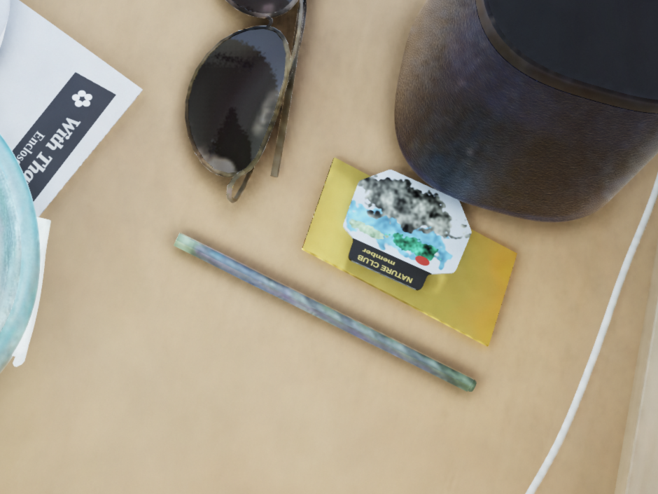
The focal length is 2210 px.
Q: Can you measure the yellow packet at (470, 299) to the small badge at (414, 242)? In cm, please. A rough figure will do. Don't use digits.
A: four centimetres
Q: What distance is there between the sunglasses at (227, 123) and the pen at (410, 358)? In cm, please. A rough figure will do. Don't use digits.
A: fourteen centimetres
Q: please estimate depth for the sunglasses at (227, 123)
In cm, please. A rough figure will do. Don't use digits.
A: one hundred three centimetres
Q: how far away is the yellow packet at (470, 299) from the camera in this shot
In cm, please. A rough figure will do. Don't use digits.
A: one hundred four centimetres
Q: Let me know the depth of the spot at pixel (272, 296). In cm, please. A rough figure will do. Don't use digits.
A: one hundred three centimetres
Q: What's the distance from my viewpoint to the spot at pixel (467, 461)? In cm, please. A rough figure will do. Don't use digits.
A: one hundred two centimetres
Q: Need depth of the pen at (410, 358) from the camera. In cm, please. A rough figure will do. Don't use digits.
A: one hundred three centimetres
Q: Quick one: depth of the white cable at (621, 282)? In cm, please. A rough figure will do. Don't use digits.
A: one hundred six centimetres
